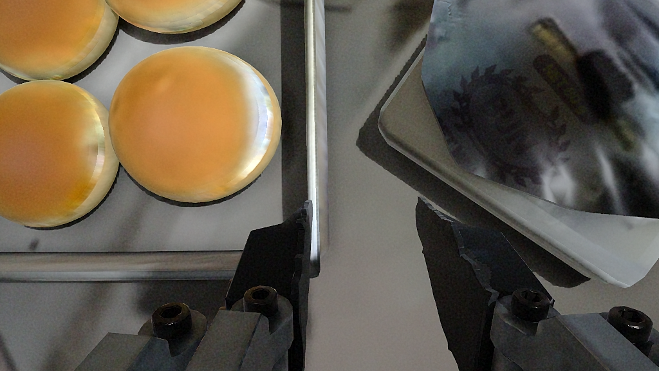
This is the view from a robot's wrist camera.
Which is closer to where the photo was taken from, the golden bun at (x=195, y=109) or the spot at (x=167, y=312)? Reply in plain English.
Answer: That would be the spot at (x=167, y=312).
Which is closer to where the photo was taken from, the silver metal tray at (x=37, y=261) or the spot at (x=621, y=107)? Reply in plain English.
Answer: That would be the spot at (x=621, y=107).
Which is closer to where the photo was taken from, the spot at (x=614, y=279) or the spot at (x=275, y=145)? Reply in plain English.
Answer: That would be the spot at (x=614, y=279).
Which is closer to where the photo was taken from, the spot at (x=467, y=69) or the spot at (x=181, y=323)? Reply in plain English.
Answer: That would be the spot at (x=181, y=323).
